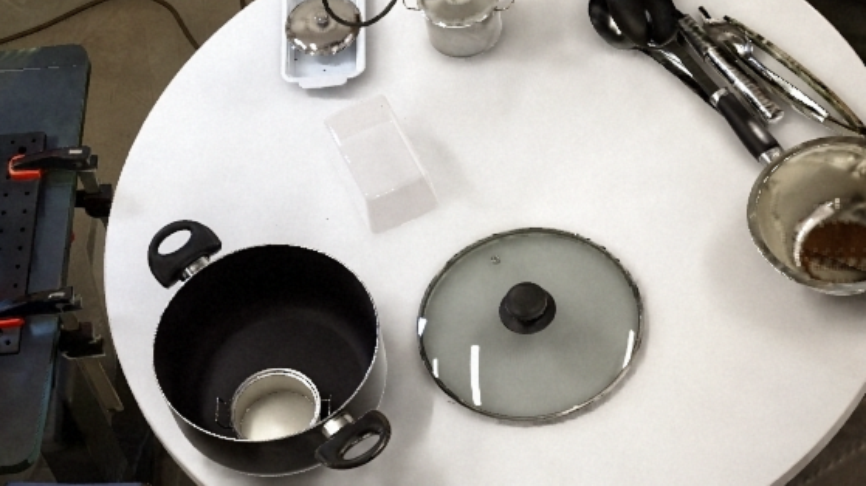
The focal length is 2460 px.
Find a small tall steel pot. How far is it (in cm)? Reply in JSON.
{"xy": [462, 42], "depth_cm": 289.0}
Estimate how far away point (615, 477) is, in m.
2.565
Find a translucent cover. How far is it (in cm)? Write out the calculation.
Location: (389, 171)
Edge pixels: (348, 107), (409, 222)
Span in pixels = sqrt((409 - 348)^2 + (222 - 107)^2) = 130 px
True span: about 15.2 cm
Depth = focal length * true span / span in pixels = 2460 * 15.2 / 130 = 287.6 cm
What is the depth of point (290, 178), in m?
2.853
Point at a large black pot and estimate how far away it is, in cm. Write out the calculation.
Location: (330, 327)
Edge pixels: (260, 244), (277, 475)
Span in pixels = sqrt((277 - 260)^2 + (475 - 244)^2) = 232 px
True span: about 25.9 cm
Depth = focal length * true span / span in pixels = 2460 * 25.9 / 232 = 274.6 cm
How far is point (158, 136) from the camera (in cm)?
291.7
